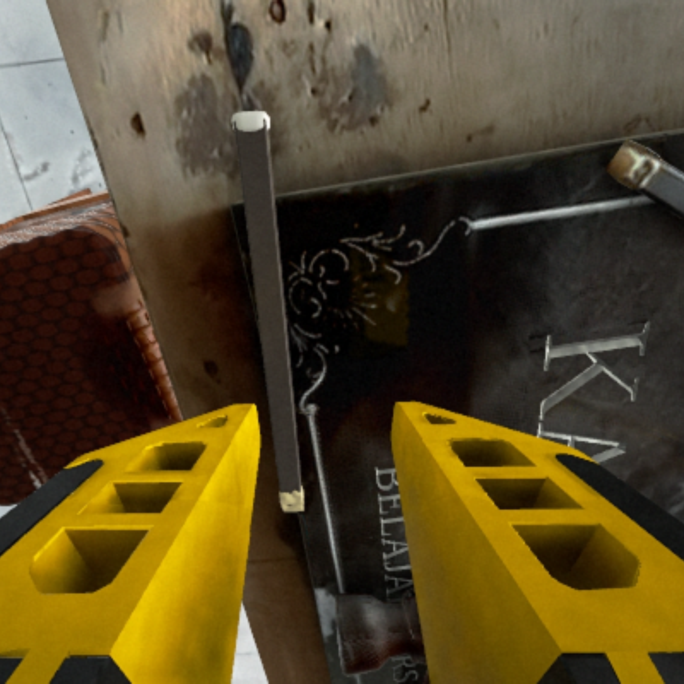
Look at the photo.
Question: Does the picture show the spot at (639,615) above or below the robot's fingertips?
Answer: below

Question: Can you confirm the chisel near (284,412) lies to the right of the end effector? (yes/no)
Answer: no

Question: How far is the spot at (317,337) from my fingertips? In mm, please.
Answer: roughly 35 mm

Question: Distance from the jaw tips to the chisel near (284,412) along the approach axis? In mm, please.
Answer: roughly 26 mm

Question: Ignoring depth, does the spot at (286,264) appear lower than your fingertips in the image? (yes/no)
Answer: no

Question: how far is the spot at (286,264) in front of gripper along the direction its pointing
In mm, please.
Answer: roughly 39 mm

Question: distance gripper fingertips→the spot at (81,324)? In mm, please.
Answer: roughly 324 mm

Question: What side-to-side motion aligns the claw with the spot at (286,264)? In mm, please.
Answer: 11 mm left

